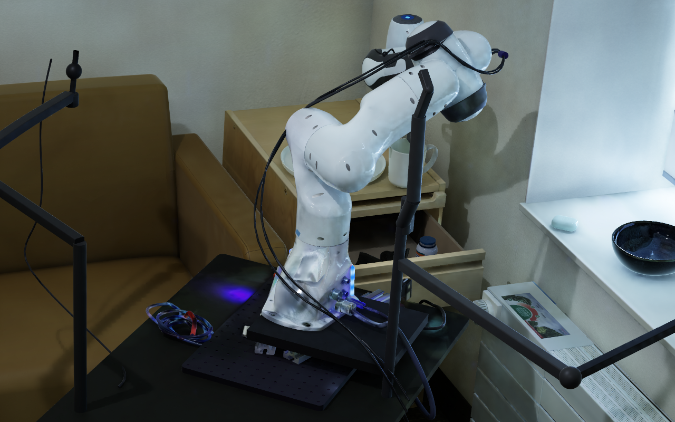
**the depth at the dark blue bowl near column 657, row 254? Answer in a sentence.**
The dark blue bowl near column 657, row 254 lies at roughly 3.94 m from the camera.

**the depth at the spot at column 80, row 347? Answer in a sentence.**
The spot at column 80, row 347 lies at roughly 3.21 m from the camera.

**the depth at the spot at column 107, row 410? Answer in a sentence.**
The spot at column 107, row 410 lies at roughly 3.29 m from the camera.

**the depth at the spot at column 620, row 114? Answer in a sentence.**
The spot at column 620, row 114 lies at roughly 4.15 m from the camera.

**the depth at the spot at column 635, row 71? Answer in a sentence.**
The spot at column 635, row 71 lies at roughly 4.11 m from the camera.

